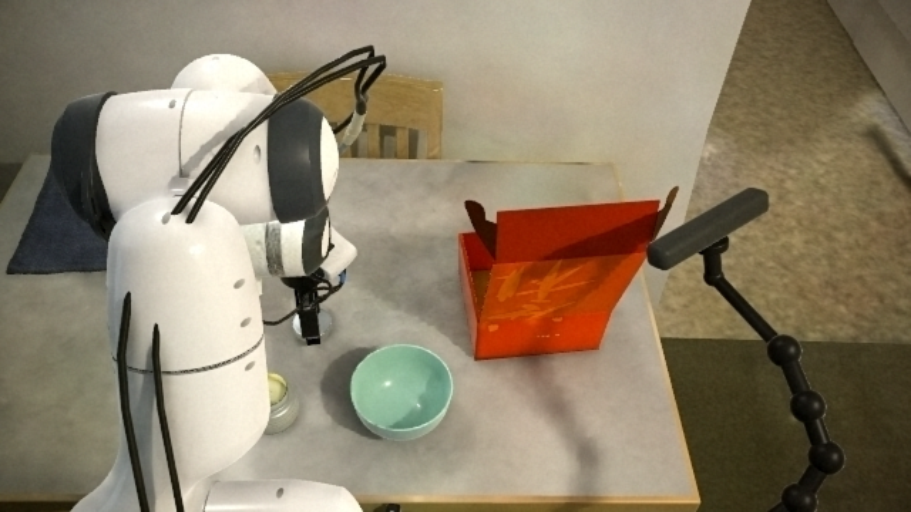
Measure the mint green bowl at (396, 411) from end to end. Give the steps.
True size: about 15.0 cm
Endpoints: (350, 392), (452, 392)
Size in pixels = 452 - 350 = 102 px
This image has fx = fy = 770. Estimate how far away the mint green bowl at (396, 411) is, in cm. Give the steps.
Depth = focal length * true size / size in pixels = 770 * 15.0 / 102 = 113.2 cm
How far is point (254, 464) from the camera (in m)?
1.11
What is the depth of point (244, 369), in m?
0.56
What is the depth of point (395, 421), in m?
1.16
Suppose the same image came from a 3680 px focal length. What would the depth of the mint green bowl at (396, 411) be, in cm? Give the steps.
Depth = focal length * true size / size in pixels = 3680 * 15.0 / 102 = 541.2 cm
